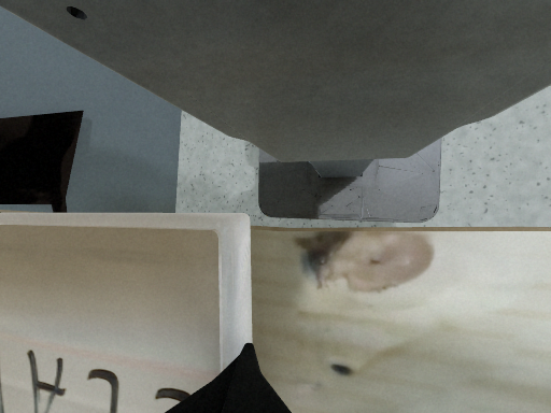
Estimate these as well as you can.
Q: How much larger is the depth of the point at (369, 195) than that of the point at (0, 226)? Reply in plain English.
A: The additional distance from the camera to the point at (369, 195), beyond the point at (0, 226), is 19.8 inches.
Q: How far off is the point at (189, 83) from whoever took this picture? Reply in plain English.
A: The depth of the point at (189, 83) is 3.8 inches.
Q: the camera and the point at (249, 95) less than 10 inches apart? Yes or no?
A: yes
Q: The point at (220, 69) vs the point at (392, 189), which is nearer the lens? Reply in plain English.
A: In the depth comparison of the point at (220, 69) and the point at (392, 189), the closer one is the point at (220, 69).
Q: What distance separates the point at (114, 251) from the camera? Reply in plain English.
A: The point at (114, 251) appears at a camera distance of 3.9 inches.
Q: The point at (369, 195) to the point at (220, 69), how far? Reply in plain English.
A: Straight-line distance, the point at (369, 195) to the point at (220, 69): 24.0 inches.
